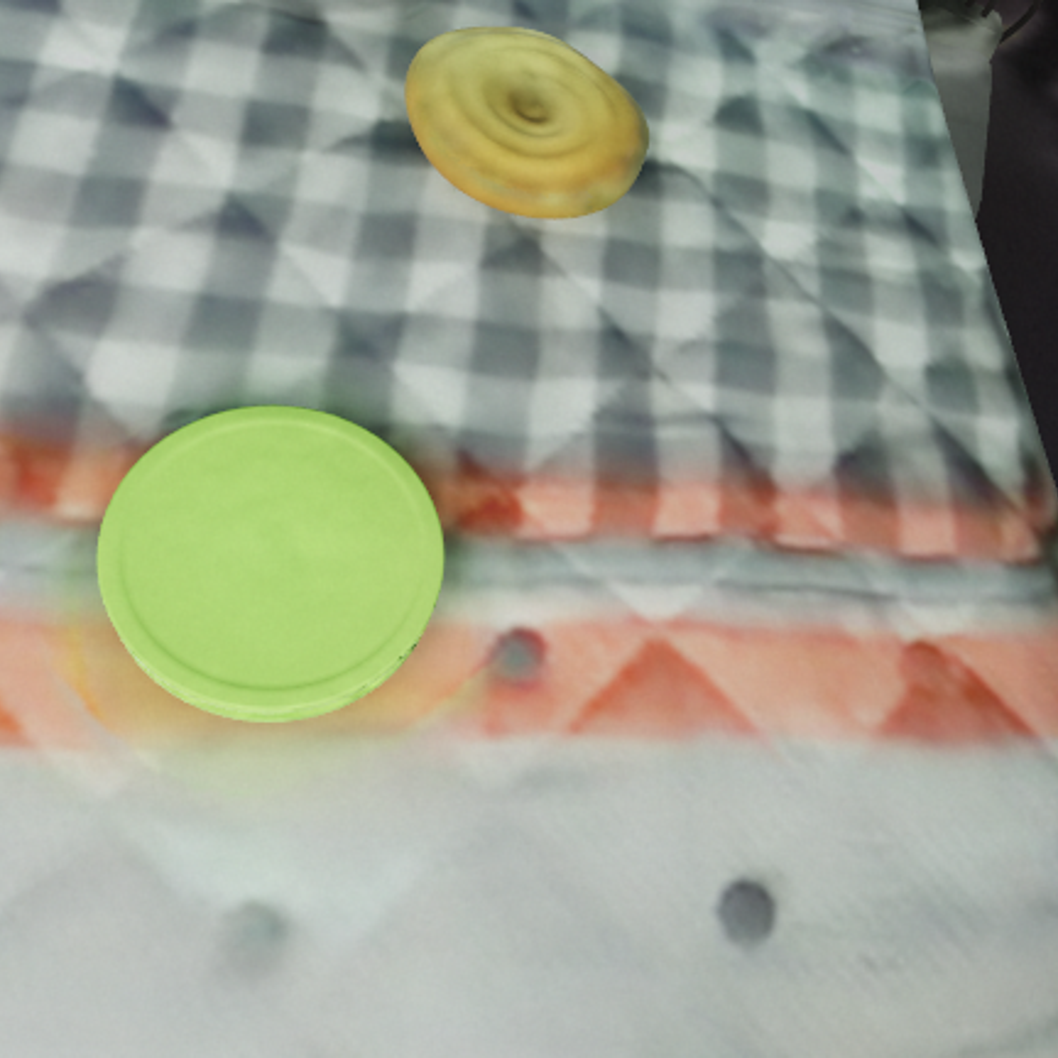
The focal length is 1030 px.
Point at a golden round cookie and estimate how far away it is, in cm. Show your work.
Position in the image: (515, 126)
Opposite edges: (409, 65), (635, 178)
Apparent span = √((635 − 409)² + (178 − 65)²) = 253 px
Real span ≈ 4.3 cm
Distance from the camera = focal length × real span ÷ apparent span = 1030 × 4.3 ÷ 253 = 17.5 cm
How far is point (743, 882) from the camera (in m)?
0.143
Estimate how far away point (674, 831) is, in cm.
14.3
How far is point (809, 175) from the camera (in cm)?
19.9
